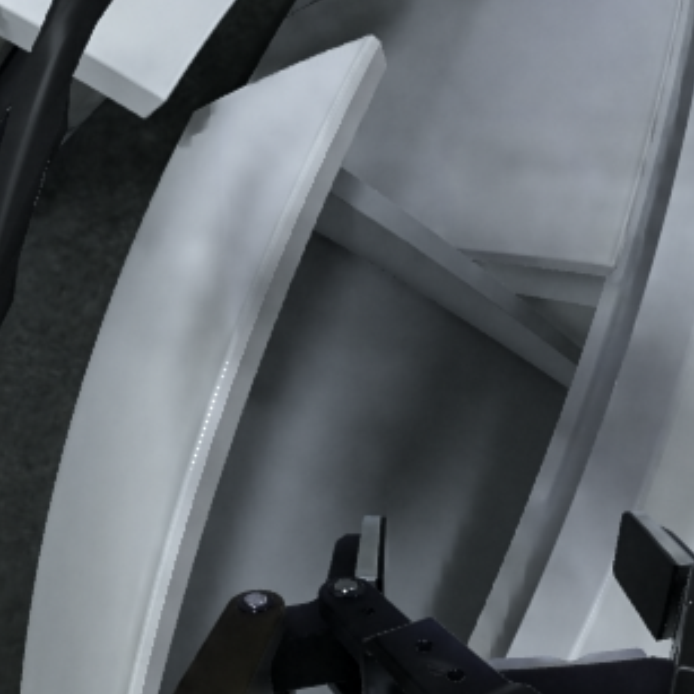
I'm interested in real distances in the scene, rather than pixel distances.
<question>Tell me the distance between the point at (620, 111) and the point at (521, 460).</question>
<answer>324 mm</answer>
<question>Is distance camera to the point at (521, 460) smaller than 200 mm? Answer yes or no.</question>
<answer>no</answer>
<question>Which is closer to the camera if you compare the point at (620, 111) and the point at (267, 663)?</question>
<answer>the point at (267, 663)</answer>
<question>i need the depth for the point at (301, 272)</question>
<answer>329 mm</answer>
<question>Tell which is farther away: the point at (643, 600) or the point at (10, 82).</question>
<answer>the point at (10, 82)</answer>
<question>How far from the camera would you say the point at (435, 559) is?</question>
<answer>455 mm</answer>
